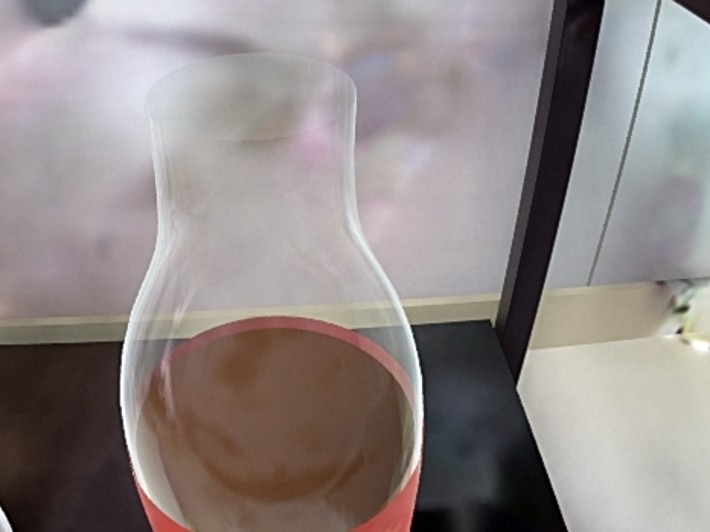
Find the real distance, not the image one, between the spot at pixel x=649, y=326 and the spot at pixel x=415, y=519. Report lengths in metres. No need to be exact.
0.17 metres
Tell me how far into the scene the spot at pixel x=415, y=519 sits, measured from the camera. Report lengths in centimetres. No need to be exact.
21 centimetres
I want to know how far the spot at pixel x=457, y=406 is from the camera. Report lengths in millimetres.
247 millimetres
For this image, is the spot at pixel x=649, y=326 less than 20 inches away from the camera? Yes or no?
yes
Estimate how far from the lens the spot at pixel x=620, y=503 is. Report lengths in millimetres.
249 millimetres
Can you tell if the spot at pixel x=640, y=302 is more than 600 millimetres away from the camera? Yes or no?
no
